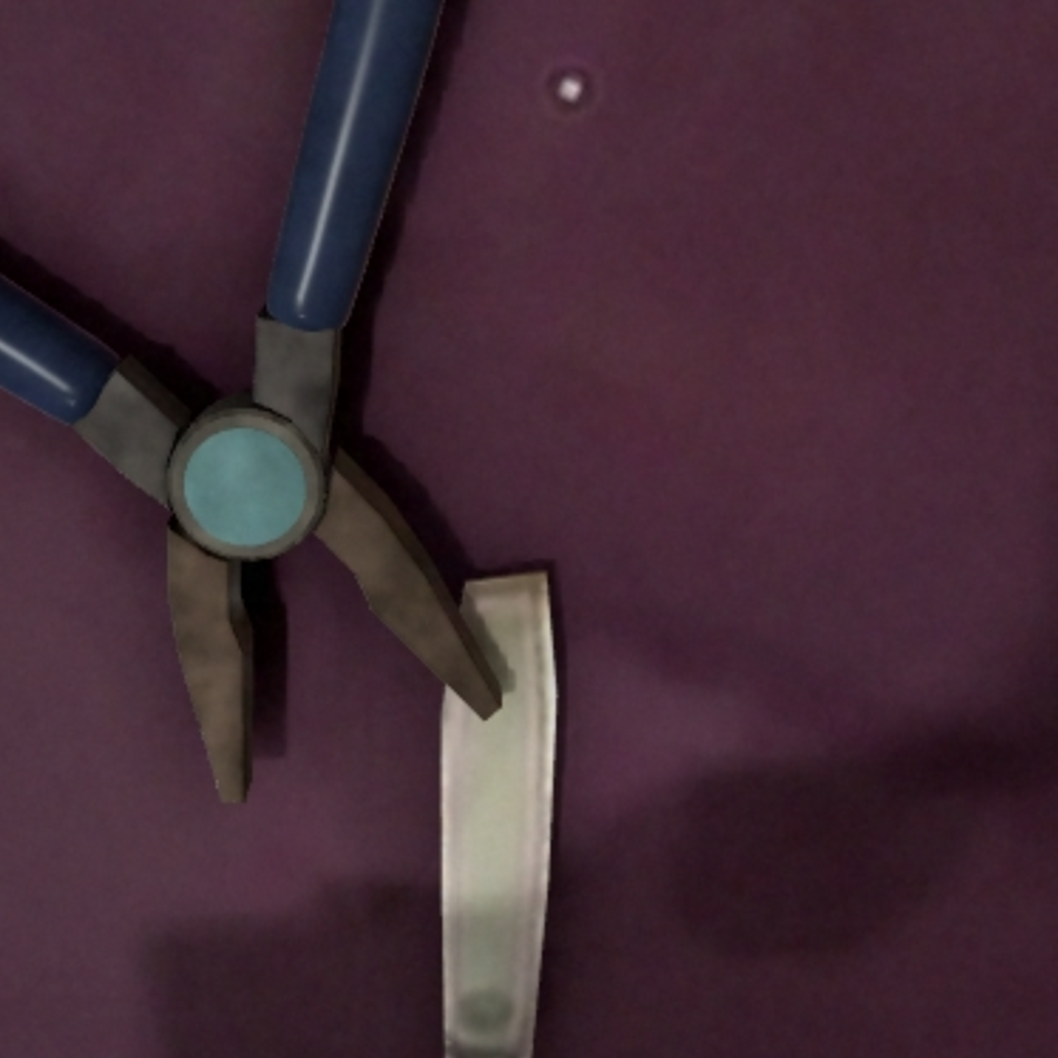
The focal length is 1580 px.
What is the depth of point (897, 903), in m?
0.196
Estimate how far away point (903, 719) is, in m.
0.188
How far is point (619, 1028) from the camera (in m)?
0.201
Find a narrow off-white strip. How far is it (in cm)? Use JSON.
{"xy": [494, 965], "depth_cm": 19.2}
